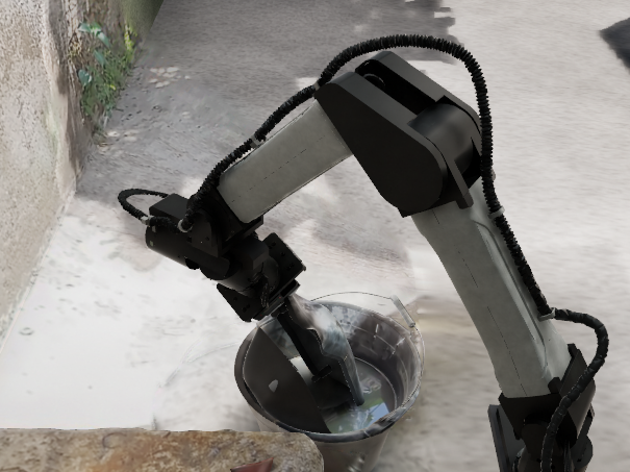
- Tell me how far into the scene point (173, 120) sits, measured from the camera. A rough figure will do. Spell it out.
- two hundred seventeen centimetres
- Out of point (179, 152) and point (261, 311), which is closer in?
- point (261, 311)
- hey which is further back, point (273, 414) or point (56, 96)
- point (56, 96)
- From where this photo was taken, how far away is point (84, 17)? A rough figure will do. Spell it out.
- one hundred ninety-three centimetres
